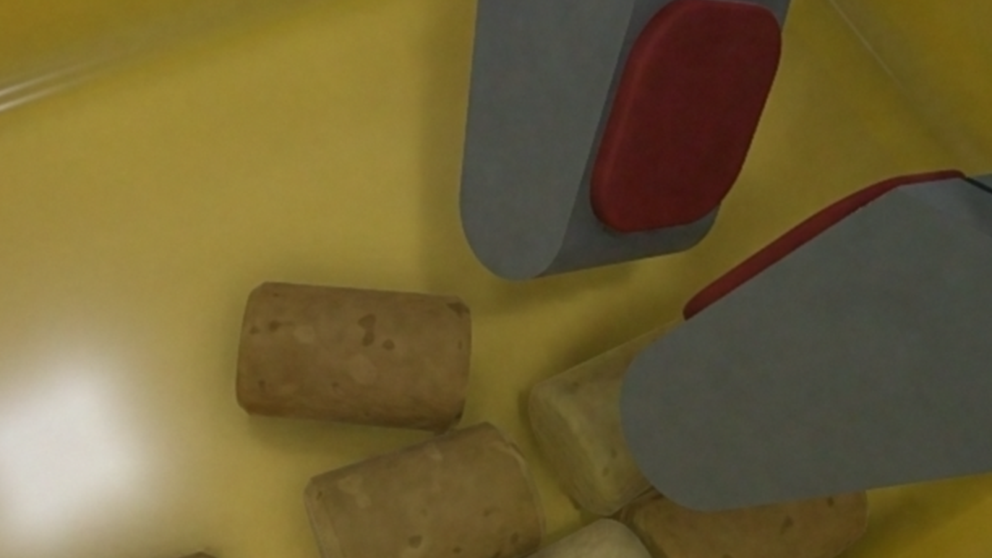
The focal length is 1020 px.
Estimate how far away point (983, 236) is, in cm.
9.0
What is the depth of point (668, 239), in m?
0.143
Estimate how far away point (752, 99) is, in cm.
13.7
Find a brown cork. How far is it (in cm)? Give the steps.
Location: (362, 378)
Edge pixels: (238, 345), (469, 365)
Apparent size = √((469 − 238)² + (365 − 345)²) = 232 px
Real size ≈ 3.4 cm
Depth = focal length × real size ÷ apparent size = 1020 × 3.4 ÷ 232 = 14.9 cm
